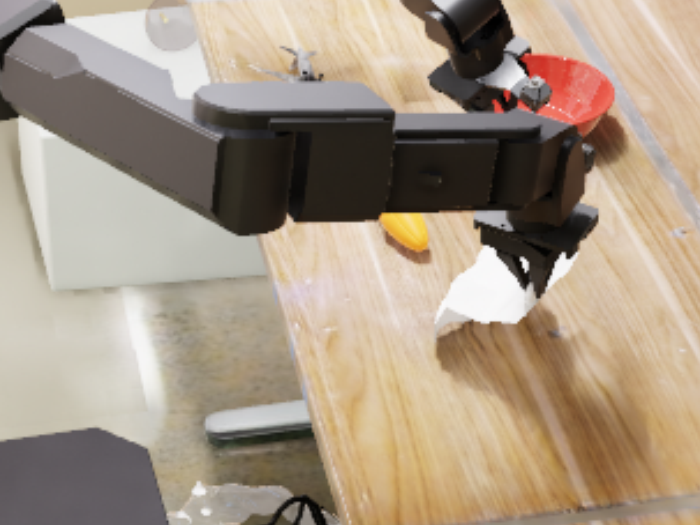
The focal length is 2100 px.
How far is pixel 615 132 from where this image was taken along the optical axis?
2.438m

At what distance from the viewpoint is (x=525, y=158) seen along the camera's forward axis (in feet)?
6.042

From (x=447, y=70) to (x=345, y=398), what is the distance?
0.457 metres

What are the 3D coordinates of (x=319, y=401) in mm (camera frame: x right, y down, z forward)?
(-29, 133, 2018)

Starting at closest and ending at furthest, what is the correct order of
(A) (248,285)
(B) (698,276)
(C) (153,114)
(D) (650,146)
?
(C) (153,114) < (B) (698,276) < (D) (650,146) < (A) (248,285)

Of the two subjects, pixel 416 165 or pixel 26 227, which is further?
pixel 26 227

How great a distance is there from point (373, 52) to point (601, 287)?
21.35 inches

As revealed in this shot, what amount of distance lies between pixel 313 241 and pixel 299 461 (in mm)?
1100

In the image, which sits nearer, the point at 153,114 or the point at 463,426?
the point at 153,114

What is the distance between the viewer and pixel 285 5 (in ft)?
8.786

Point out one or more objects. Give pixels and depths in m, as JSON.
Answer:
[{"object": "white cloth", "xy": [481, 287], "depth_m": 2.049}]

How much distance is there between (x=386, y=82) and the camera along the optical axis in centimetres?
252.4

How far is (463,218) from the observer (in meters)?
2.285

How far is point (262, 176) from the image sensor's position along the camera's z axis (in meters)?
1.731

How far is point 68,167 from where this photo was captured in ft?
11.505

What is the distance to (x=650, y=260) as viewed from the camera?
2227 mm

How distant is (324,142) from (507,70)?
22.51 inches

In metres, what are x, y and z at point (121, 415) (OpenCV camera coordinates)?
(-0.369, 0.246, 3.374)
